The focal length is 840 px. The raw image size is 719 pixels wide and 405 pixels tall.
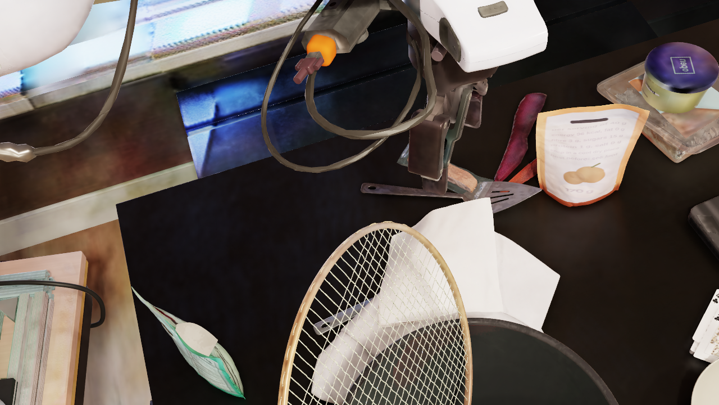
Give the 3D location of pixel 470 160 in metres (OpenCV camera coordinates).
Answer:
(0.171, -0.065, 1.300)

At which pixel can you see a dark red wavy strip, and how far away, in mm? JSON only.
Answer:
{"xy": [515, 146], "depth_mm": 1300}

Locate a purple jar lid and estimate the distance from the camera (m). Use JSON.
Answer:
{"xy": [676, 75], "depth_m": 1.195}

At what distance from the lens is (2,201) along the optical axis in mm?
2063

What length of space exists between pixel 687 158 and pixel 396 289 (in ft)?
1.616

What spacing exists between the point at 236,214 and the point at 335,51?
68.0 cm

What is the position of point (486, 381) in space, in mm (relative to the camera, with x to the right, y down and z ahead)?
(139, 195, 924)

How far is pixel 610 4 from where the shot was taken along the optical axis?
74.26 inches

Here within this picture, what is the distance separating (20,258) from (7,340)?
41.34 inches

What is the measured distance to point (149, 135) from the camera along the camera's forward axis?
6.697ft

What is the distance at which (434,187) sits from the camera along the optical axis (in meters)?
0.743

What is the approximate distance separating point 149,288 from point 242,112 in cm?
65.8

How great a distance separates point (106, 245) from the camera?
2.189 metres

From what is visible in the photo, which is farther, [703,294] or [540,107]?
[540,107]

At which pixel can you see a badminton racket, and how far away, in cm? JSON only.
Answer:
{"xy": [405, 229], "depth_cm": 75.0}

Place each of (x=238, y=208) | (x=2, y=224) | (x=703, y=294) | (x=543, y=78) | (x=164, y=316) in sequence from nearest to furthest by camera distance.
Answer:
(x=164, y=316) → (x=703, y=294) → (x=238, y=208) → (x=543, y=78) → (x=2, y=224)

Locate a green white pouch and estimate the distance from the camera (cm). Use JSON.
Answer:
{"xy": [228, 376], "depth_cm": 103.5}

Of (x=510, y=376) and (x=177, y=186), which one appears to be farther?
(x=177, y=186)

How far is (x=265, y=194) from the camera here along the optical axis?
1300 mm

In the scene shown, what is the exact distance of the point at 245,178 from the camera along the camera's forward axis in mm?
1322

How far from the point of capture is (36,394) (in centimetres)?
115.0
